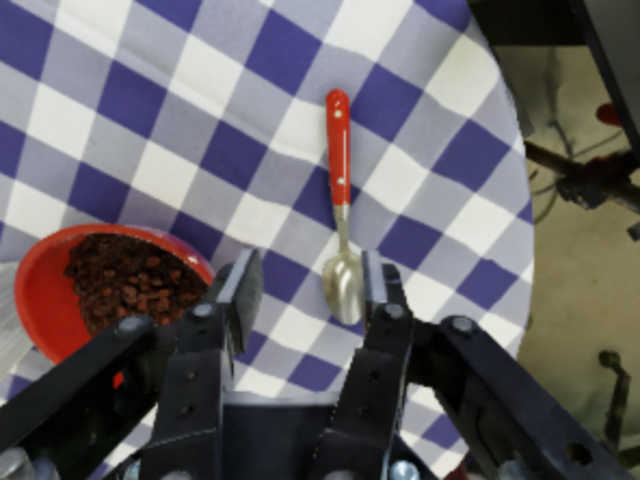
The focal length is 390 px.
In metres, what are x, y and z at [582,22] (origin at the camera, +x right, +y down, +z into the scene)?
(0.165, -0.136, 0.227)

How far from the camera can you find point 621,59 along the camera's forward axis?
227 millimetres

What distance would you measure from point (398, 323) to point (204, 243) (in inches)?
10.36

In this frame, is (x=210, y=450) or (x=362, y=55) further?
(x=362, y=55)

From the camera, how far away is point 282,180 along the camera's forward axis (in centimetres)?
31.2

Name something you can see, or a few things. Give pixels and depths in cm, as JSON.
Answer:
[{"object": "spoon", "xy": [340, 303], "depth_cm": 34.3}, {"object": "red bowl", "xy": [59, 334], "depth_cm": 34.3}]

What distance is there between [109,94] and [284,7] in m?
0.143

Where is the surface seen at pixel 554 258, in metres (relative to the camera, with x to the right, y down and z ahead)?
(0.717, 0.054, 1.148)

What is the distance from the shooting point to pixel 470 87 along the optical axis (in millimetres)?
270

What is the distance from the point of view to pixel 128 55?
278 millimetres

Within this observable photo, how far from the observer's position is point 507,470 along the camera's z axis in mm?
79

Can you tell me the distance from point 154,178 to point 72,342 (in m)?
0.158

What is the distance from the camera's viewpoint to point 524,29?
49.1cm

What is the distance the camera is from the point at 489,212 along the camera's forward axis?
31.2 centimetres

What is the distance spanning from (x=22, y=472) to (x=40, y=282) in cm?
28.7

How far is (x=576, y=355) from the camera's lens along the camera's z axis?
1.312 meters

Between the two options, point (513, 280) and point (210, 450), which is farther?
point (513, 280)

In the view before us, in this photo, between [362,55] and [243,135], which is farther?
[243,135]
